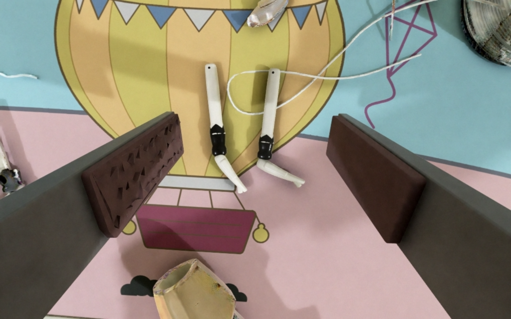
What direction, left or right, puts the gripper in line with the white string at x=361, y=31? I'd say right.
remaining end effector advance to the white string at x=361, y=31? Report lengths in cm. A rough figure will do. About 8 centimetres.
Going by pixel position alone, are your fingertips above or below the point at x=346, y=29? The fingertips appear below the point at x=346, y=29 in the picture.
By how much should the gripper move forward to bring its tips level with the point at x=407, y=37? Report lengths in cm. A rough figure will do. 8 centimetres more.
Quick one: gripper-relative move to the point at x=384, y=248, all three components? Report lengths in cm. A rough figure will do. About 10 centimetres to the right, 10 centimetres down and 2 centimetres forward.
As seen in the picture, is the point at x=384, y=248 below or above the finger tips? The point at x=384, y=248 appears below the finger tips in the picture.
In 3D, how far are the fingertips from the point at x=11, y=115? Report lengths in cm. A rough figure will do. About 19 centimetres from the point at x=11, y=115.
